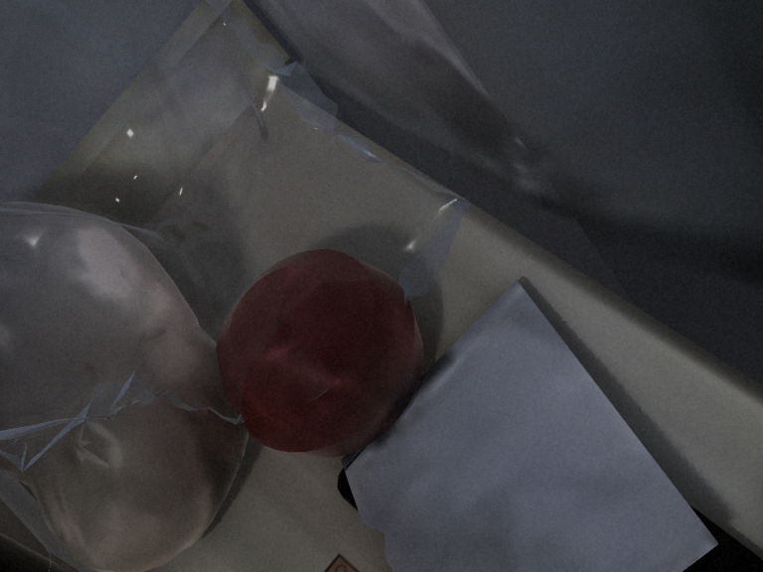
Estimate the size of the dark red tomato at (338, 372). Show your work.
Real size ≈ 7.3 cm
Edge pixels: (277, 450), (396, 299)
Apparent size = sqrt((396 - 277)^2 + (450 - 299)^2) = 192 px
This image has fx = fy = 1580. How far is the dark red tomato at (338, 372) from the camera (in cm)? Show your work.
Depth = focal length * real size / apparent size = 1580 * 7.3 / 192 = 60.1 cm
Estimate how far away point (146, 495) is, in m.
0.594
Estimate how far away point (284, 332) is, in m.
0.593
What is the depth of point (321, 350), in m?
0.584
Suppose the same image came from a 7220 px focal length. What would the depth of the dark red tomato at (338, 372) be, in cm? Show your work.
Depth = focal length * real size / apparent size = 7220 * 7.3 / 192 = 274.5 cm
